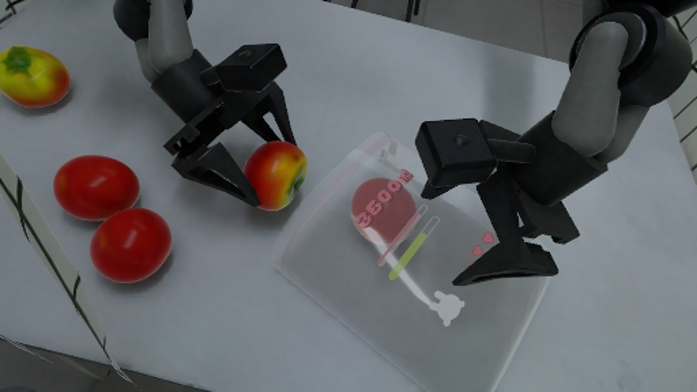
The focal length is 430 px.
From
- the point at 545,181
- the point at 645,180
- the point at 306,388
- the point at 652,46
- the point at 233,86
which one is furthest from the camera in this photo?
the point at 645,180

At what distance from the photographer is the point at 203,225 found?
1.513 feet

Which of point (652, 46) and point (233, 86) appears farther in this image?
point (233, 86)

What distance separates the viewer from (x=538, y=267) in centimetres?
31.2

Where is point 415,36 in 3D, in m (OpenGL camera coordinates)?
(0.111, 0.263, -0.705)

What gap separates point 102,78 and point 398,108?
393 mm

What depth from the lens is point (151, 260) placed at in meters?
0.390

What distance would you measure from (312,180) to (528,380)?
0.312 meters

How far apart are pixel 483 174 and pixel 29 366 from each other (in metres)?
1.187

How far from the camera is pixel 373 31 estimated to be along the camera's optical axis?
2.280 feet

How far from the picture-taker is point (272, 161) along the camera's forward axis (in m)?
0.412

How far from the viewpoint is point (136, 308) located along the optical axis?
0.404 meters

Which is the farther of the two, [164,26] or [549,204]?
[164,26]

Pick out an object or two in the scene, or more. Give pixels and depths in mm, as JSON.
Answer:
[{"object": "tomato", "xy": [282, 161], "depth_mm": 414}]

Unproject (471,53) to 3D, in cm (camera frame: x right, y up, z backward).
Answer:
(20.1, 23.3, -70.1)

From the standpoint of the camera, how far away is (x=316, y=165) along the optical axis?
52.8cm

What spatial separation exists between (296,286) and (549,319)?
272mm

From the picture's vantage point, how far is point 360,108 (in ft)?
1.949
